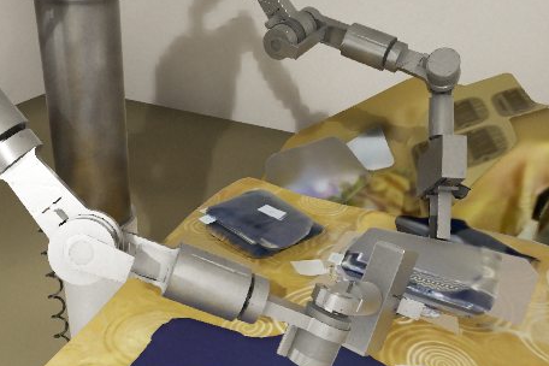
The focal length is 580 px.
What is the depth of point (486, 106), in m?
2.377
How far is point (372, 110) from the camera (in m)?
2.709
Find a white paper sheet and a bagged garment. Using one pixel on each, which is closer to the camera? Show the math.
White paper sheet: pixel (371, 146), depth ≈ 250.1 cm
Bagged garment: pixel (254, 224), depth ≈ 120.1 cm
Compare the depths: 120.1 < 250.1
Answer: bagged garment
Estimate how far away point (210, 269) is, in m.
0.687
